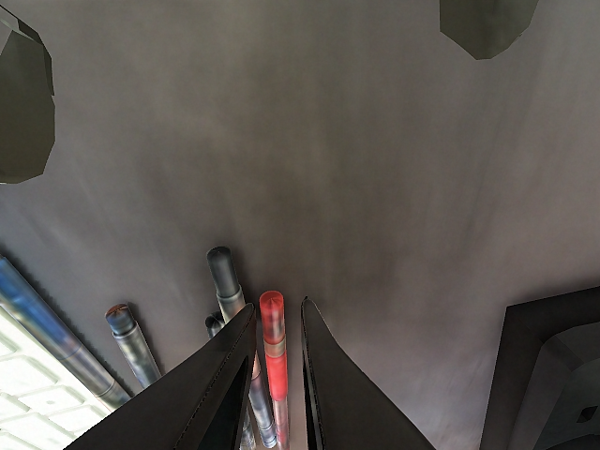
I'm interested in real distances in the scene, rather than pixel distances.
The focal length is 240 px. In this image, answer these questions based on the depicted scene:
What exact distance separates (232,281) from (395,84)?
0.252ft

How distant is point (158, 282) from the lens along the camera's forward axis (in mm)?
91

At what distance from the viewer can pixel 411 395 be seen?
0.465 ft

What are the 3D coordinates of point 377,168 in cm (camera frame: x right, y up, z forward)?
(2.3, 1.7, 7.1)

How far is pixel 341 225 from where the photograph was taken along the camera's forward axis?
8.1cm

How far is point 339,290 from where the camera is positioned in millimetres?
96

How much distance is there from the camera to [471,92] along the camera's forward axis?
6.2cm

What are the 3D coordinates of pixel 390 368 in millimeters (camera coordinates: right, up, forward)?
(48, -77, 127)

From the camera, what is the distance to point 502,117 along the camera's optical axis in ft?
0.214

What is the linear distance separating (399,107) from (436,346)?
11.4cm

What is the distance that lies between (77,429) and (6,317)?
0.084m

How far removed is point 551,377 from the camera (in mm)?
87

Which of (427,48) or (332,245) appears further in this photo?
(332,245)

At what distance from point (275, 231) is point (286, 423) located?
0.130 m

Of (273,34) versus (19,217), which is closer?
(273,34)

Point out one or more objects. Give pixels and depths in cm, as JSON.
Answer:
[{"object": "long pen", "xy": [42, 319], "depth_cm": 9.0}, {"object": "silver pen", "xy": [128, 343], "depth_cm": 9.6}]

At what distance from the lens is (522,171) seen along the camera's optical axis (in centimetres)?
7.3
